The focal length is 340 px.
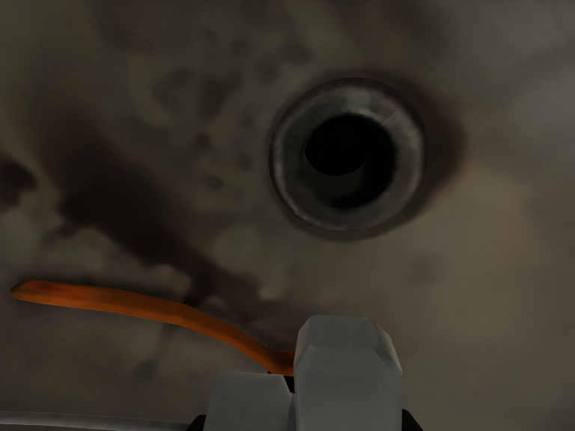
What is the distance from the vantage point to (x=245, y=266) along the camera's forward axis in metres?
0.155

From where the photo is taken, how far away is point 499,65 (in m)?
0.105

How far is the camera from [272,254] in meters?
0.154

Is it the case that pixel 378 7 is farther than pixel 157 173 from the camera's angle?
No

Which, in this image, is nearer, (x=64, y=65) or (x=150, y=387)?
(x=64, y=65)

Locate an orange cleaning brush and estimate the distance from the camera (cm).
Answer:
(256, 351), 15.3 cm

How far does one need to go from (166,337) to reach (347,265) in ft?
0.304

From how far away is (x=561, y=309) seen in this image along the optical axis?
0.504ft

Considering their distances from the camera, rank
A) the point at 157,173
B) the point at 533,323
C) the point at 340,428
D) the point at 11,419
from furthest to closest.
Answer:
1. the point at 533,323
2. the point at 157,173
3. the point at 11,419
4. the point at 340,428

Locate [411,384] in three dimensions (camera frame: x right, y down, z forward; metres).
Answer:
(0.066, 0.089, 0.179)

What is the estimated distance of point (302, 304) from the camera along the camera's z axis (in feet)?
0.534

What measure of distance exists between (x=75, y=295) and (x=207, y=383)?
7.7cm

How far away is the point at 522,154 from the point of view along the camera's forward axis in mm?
120

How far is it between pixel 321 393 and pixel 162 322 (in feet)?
0.353

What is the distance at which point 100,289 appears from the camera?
147mm

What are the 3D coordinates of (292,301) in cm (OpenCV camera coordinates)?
(0.2, 4.2, 16.2)

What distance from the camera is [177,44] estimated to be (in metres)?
0.117

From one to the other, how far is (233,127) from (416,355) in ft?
0.468
